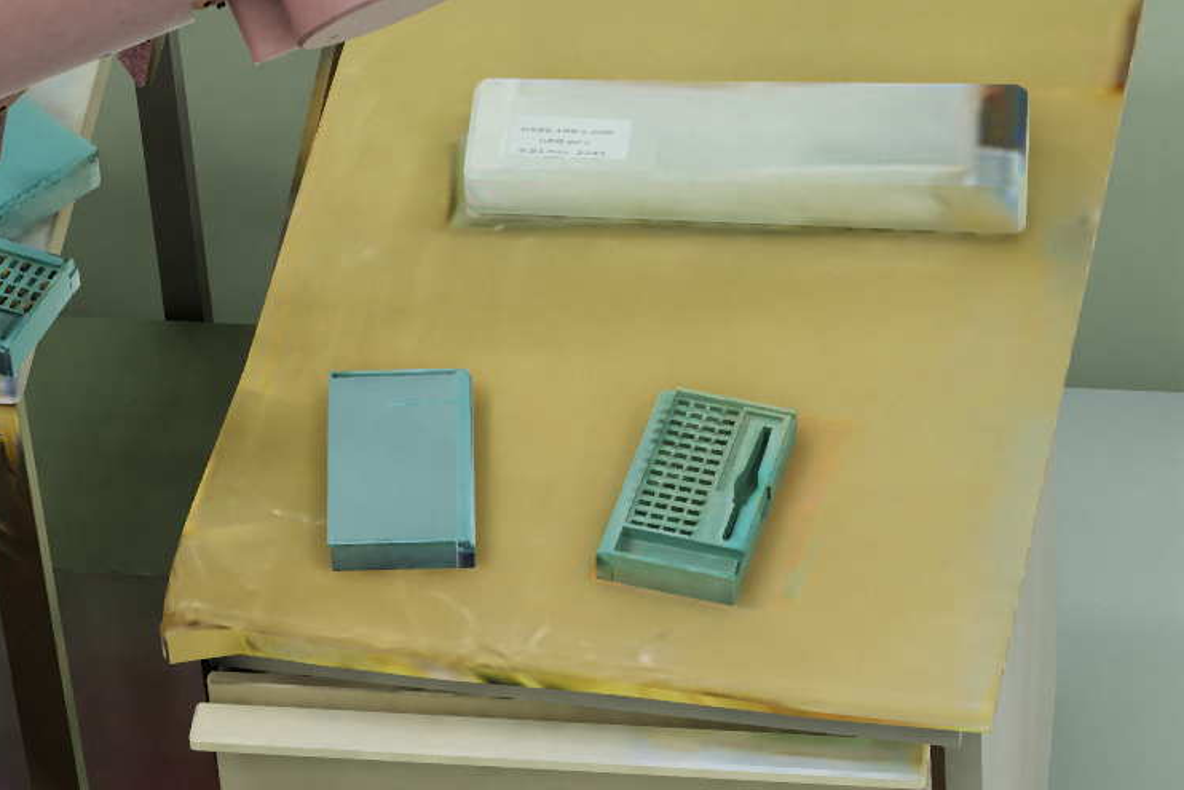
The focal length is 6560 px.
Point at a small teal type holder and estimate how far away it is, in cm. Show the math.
Pixel: (726, 444)
Edge pixels: (630, 470), (765, 520)
Apparent size = √((765 - 630)² + (520 - 470)²) = 144 px
True size ≈ 7.1 cm
Depth = focal length · true size / apparent size = 6560 · 7.1 / 144 = 323.4 cm
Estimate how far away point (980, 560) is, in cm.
318.2
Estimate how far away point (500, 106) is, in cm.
339.5
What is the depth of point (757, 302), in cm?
332.2
